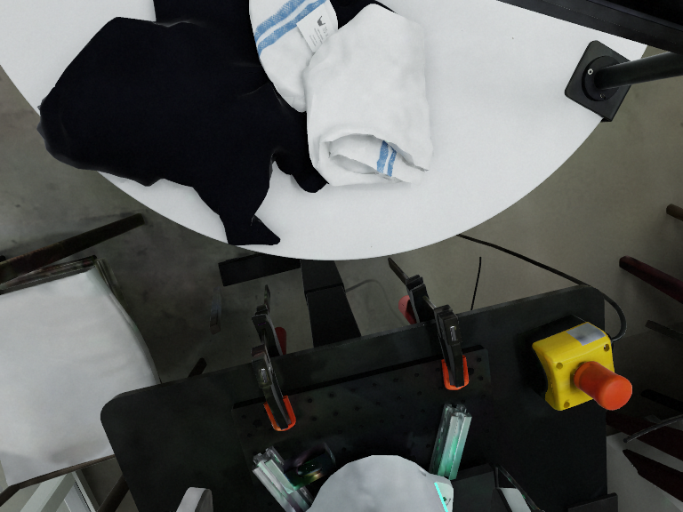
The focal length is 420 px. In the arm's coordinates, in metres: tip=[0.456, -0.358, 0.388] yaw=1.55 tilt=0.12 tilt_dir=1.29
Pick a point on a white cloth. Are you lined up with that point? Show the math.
White cloth: at (368, 129)
Where the gripper would land: (305, 225)
Gap right in the picture ≈ 0.071 m
Gap up in the picture ≈ 0.126 m
Picture right, in the arm's axes = (cos(yaw), sin(yaw)) = (cos(1.55), sin(1.55)) = (0.021, 1.000)
Picture up, in the arm's axes = (-sin(yaw), cos(yaw)) = (-1.000, 0.021)
Move = gap right * picture right + gap up * picture up = 0.071 * (0.021, 1.000) + 0.126 * (-1.000, 0.021) = (-0.125, 0.074) m
Goal = tip + move = (0.456, -0.358) + (-0.125, 0.074) = (0.331, -0.284) m
Length of the move = sqrt((-0.125)^2 + 0.074^2) = 0.145 m
Lined up (within 0.02 m)? 0.145 >= 0.02, so no
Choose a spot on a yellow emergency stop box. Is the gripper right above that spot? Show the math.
Yellow emergency stop box: at (564, 350)
Where the gripper would land: (305, 225)
Gap right in the picture ≈ 0.270 m
Gap up in the picture ≈ -0.107 m
Picture right, in the arm's axes = (cos(yaw), sin(yaw)) = (cos(1.55), sin(1.55)) = (0.021, 1.000)
Picture up, in the arm's axes = (-sin(yaw), cos(yaw)) = (-1.000, 0.021)
Move = gap right * picture right + gap up * picture up = 0.270 * (0.021, 1.000) + (-0.107) * (-1.000, 0.021) = (0.113, 0.268) m
Goal = tip + move = (0.456, -0.358) + (0.113, 0.268) = (0.569, -0.090) m
Length of the move = sqrt(0.113^2 + 0.268^2) = 0.291 m
Lined up (within 0.02 m)? 0.291 >= 0.02, so no
